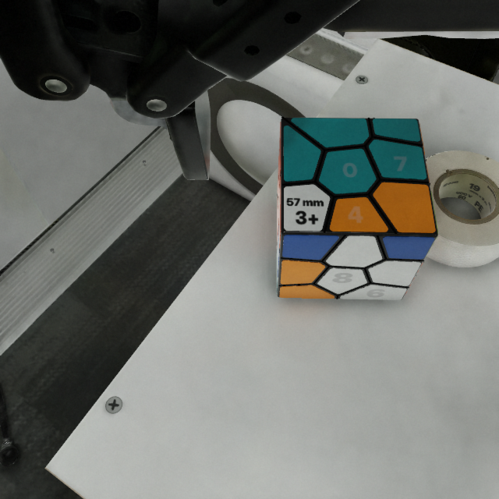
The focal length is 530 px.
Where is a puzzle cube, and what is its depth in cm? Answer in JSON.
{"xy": [330, 245], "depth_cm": 20.1}
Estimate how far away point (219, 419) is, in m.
0.218
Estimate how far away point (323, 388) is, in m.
0.224
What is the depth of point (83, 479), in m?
0.208
